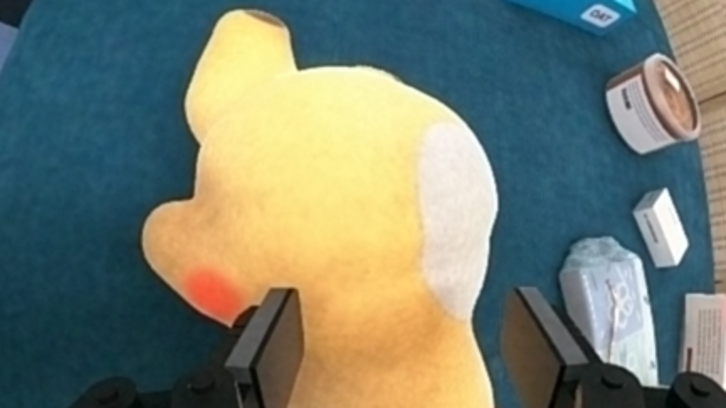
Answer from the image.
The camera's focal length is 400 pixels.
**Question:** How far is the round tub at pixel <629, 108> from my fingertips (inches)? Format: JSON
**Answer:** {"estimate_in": 12.8}

